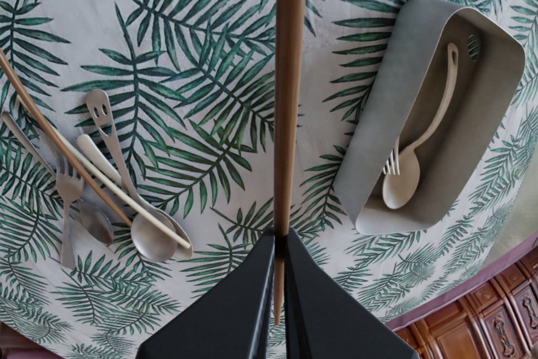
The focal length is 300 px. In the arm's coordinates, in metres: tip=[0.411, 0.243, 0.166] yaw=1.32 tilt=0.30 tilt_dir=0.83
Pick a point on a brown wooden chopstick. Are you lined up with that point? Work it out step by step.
Brown wooden chopstick: at (12, 74)
Going straight down, the gripper lands at: (237, 101)
Error right in the image: about -0.146 m
Error up in the image: about 0.059 m
Image right, in the arm's axes = (cos(yaw), sin(yaw)) = (cos(1.32), sin(1.32)) = (0.248, 0.969)
Image up, in the arm's axes = (-sin(yaw), cos(yaw)) = (-0.969, 0.248)
Move = error right * image right + error up * image up = -0.146 * (0.248, 0.969) + 0.059 * (-0.969, 0.248) = (-0.093, -0.127) m
Target = tip + move = (0.411, 0.243) + (-0.093, -0.127) = (0.318, 0.116) m
Length of the move = sqrt((-0.093)^2 + (-0.127)^2) = 0.157 m
Lined up (within 0.02 m)? 0.157 >= 0.02, so no
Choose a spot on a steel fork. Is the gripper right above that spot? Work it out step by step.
Steel fork: at (74, 190)
Going straight down, the gripper lands at: (237, 101)
Error right in the image: about -0.154 m
Error up in the image: about -0.060 m
Image right, in the arm's axes = (cos(yaw), sin(yaw)) = (cos(1.32), sin(1.32)) = (0.248, 0.969)
Image up, in the arm's axes = (-sin(yaw), cos(yaw)) = (-0.969, 0.248)
Move = error right * image right + error up * image up = -0.154 * (0.248, 0.969) + (-0.060) * (-0.969, 0.248) = (0.020, -0.164) m
Target = tip + move = (0.411, 0.243) + (0.020, -0.164) = (0.431, 0.079) m
Length of the move = sqrt(0.020^2 + (-0.164)^2) = 0.165 m
Lined up (within 0.02 m)? 0.165 >= 0.02, so no
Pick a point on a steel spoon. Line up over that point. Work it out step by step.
Steel spoon: at (97, 97)
Going straight down, the gripper lands at: (237, 101)
Error right in the image: about -0.105 m
Error up in the image: about 0.020 m
Image right, in the arm's axes = (cos(yaw), sin(yaw)) = (cos(1.32), sin(1.32)) = (0.248, 0.969)
Image up, in the arm's axes = (-sin(yaw), cos(yaw)) = (-0.969, 0.248)
Move = error right * image right + error up * image up = -0.105 * (0.248, 0.969) + 0.020 * (-0.969, 0.248) = (-0.045, -0.097) m
Target = tip + move = (0.411, 0.243) + (-0.045, -0.097) = (0.366, 0.146) m
Length of the move = sqrt((-0.045)^2 + (-0.097)^2) = 0.107 m
Lined up before moving (within 0.02 m)? 0.107 >= 0.02, so no
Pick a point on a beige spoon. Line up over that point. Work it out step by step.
Beige spoon: at (409, 175)
Going straight down, the gripper lands at: (237, 101)
Error right in the image: about 0.182 m
Error up in the image: about -0.095 m
Image right, in the arm's axes = (cos(yaw), sin(yaw)) = (cos(1.32), sin(1.32)) = (0.248, 0.969)
Image up, in the arm's axes = (-sin(yaw), cos(yaw)) = (-0.969, 0.248)
Move = error right * image right + error up * image up = 0.182 * (0.248, 0.969) + (-0.095) * (-0.969, 0.248) = (0.137, 0.153) m
Target = tip + move = (0.411, 0.243) + (0.137, 0.153) = (0.548, 0.396) m
Length of the move = sqrt(0.137^2 + 0.153^2) = 0.205 m
Lined up before moving (within 0.02 m)? 0.205 >= 0.02, so no
